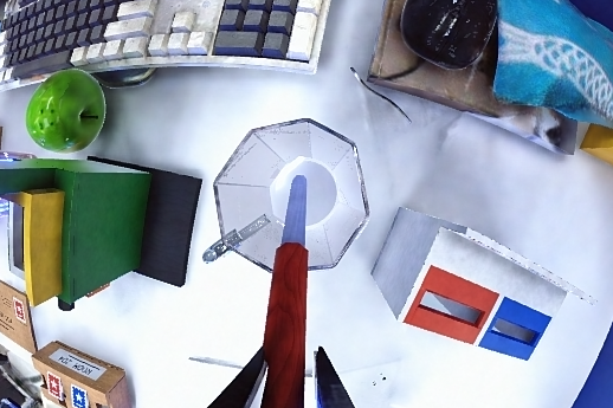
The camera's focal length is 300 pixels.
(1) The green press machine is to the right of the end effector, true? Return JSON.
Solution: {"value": false}
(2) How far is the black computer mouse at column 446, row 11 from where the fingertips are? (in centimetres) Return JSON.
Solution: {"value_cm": 24.3}
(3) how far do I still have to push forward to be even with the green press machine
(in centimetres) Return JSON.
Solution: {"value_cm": 5.9}
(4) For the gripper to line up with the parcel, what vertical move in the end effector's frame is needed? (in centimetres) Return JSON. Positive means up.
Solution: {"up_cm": -15.9}
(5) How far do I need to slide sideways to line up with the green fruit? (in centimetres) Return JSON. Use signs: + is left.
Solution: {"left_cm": 20.4}
